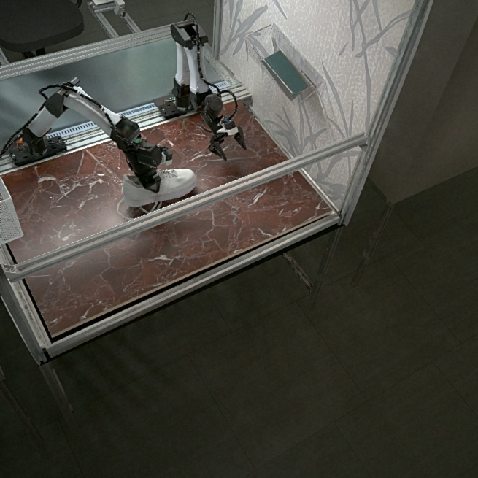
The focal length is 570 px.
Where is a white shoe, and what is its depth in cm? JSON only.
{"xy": [184, 183], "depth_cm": 210.7}
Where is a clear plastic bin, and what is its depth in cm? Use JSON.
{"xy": [257, 44], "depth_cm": 222.8}
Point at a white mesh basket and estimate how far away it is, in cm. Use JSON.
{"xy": [6, 197], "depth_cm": 171.2}
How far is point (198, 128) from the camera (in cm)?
238.2
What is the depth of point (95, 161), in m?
2.206
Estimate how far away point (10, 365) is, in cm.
248.5
